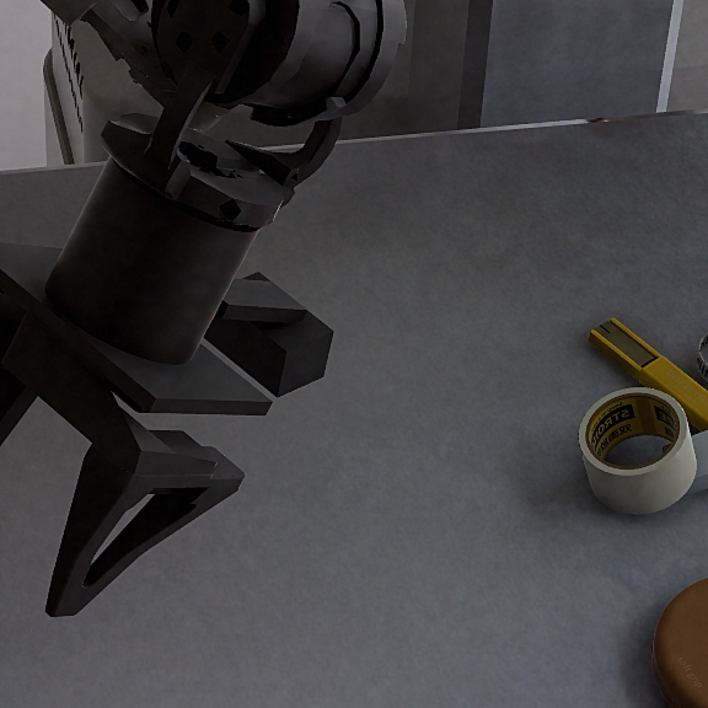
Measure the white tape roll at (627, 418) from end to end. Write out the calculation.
Physical size ≈ 5.6 cm
Edges: (622, 389), (653, 512)
Apparent size = √((653 - 622)² + (512 - 389)²) = 127 px
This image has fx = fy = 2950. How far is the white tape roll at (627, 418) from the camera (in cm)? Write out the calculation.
Depth = focal length · physical size / apparent size = 2950 · 5.6 / 127 = 130.1 cm
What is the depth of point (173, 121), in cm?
96.2
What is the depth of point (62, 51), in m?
1.877
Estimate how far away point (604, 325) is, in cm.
138.3
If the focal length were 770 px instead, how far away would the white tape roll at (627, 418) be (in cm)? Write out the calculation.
Depth = focal length · physical size / apparent size = 770 · 5.6 / 127 = 34.0 cm
